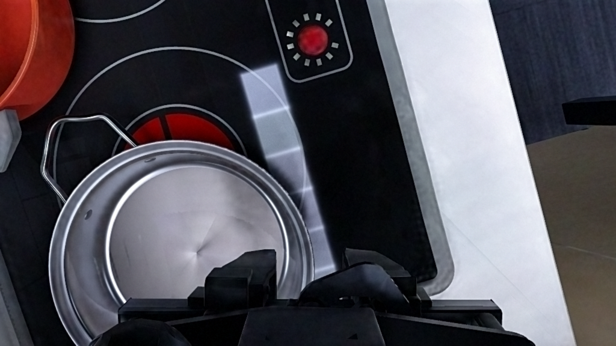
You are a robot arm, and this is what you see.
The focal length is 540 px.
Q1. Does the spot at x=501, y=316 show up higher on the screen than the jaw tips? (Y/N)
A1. N.

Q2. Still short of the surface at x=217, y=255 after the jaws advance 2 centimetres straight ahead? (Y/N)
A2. Y

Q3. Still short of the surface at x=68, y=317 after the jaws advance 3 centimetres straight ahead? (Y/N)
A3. N

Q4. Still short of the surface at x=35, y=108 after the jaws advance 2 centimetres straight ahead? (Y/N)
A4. Y

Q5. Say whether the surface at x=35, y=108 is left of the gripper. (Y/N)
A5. Y

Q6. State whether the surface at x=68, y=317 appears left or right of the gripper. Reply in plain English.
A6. Left, no doubt.

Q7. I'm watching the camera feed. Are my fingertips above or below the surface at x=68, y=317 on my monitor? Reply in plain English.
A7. The fingertips appear above the surface at x=68, y=317 in the 2D image.

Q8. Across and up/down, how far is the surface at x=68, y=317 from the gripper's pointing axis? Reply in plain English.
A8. It's 9.2 centimetres left and 2.1 centimetres down.

